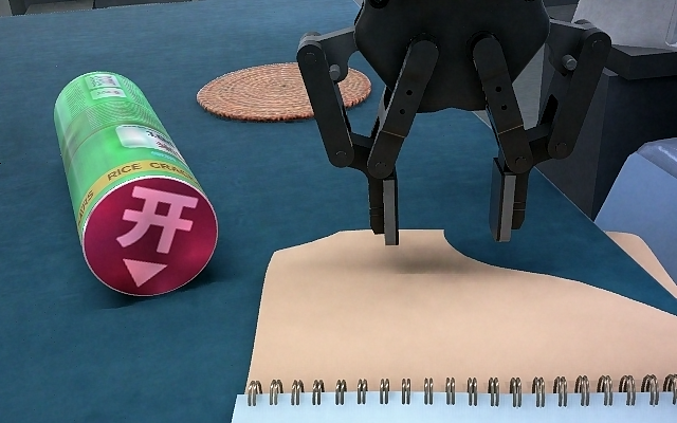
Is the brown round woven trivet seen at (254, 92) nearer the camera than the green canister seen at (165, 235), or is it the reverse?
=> The green canister.
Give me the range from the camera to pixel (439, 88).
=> 317 millimetres.
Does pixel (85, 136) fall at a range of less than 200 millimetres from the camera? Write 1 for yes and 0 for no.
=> 0
